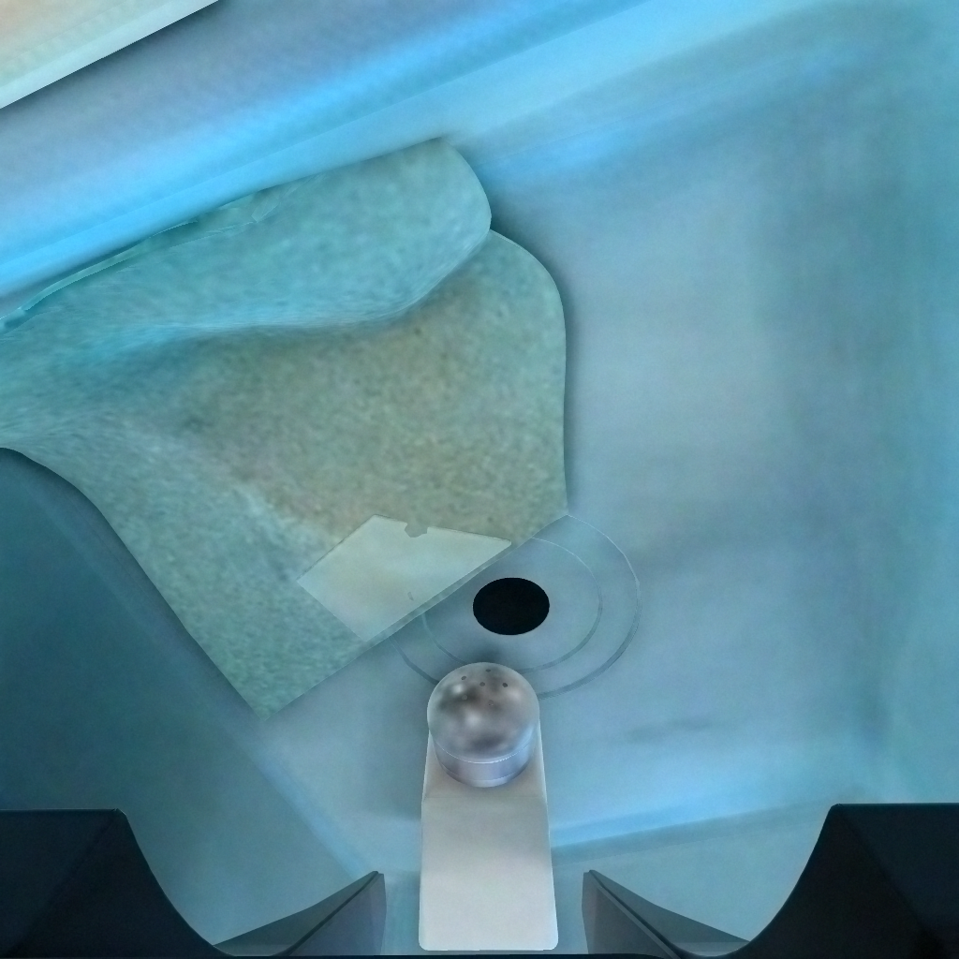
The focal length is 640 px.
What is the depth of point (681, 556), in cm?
13.8
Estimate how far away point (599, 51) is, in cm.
5.9
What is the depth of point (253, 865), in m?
0.155
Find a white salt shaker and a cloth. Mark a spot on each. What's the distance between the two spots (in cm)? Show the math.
White salt shaker: pixel (491, 743), depth ≈ 13.2 cm
Cloth: pixel (341, 478), depth ≈ 12.4 cm
Difference in the image plane ≈ 6.2 cm
Depth difference = 13.2 − 12.4 = 0.8 cm
Total distance = √(difference in the image plane² + depth difference²) = √(6.2² + 0.8²) = 6.3 cm
